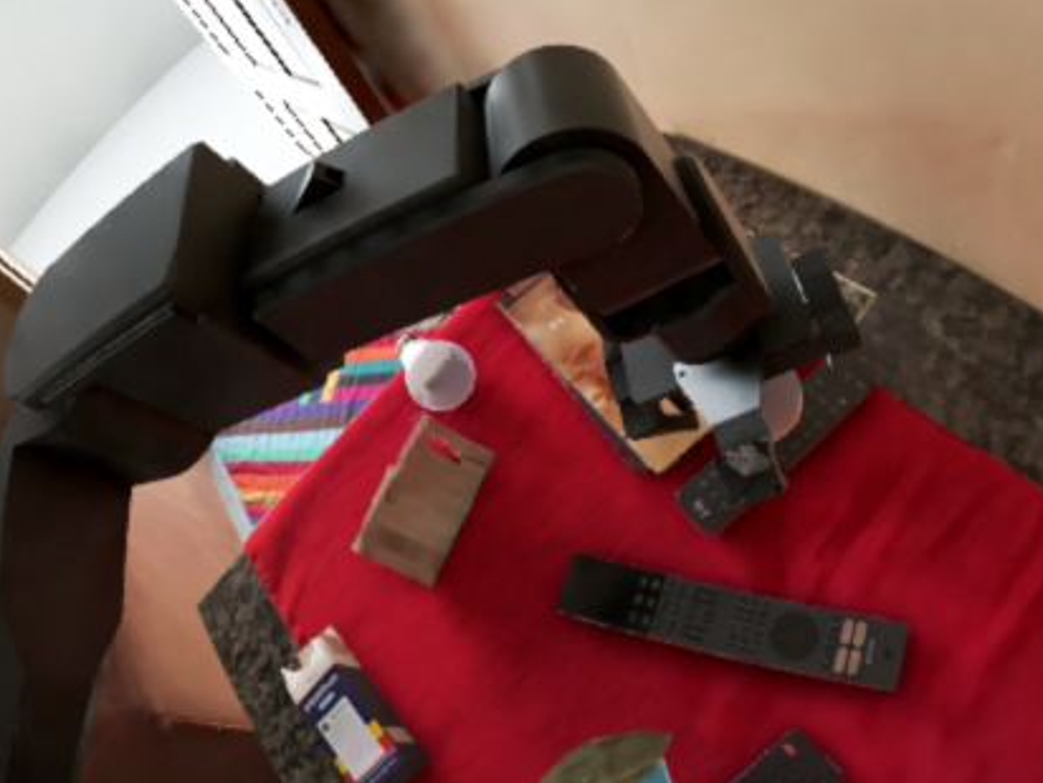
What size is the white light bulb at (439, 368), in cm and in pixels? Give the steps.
Physical span ≈ 5.7 cm
Endpoints: (405, 380), (470, 358)
Span in the image = √((470 − 405)² + (380 − 358)²) = 69 px
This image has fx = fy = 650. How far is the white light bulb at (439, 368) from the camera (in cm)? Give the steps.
Distance from the camera = focal length × physical span ÷ span in the image = 650 × 5.7 ÷ 69 = 53.7 cm
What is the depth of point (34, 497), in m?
0.256
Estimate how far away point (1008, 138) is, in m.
0.334
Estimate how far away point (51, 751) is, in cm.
23.7
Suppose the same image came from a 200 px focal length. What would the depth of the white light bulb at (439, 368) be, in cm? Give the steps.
Distance from the camera = focal length × physical span ÷ span in the image = 200 × 5.7 ÷ 69 = 16.5 cm
